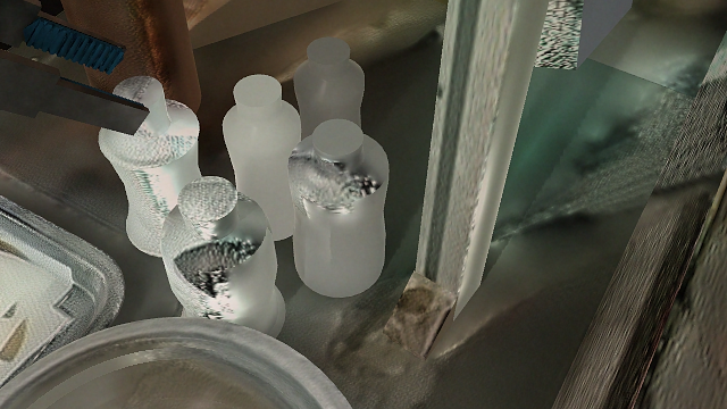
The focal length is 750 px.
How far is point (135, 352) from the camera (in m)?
0.39
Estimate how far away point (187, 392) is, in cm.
39.4
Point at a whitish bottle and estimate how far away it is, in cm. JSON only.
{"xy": [202, 270], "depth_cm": 36.2}
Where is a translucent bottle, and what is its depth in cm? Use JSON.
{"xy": [336, 214], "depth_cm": 38.9}
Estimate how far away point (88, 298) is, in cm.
44.3
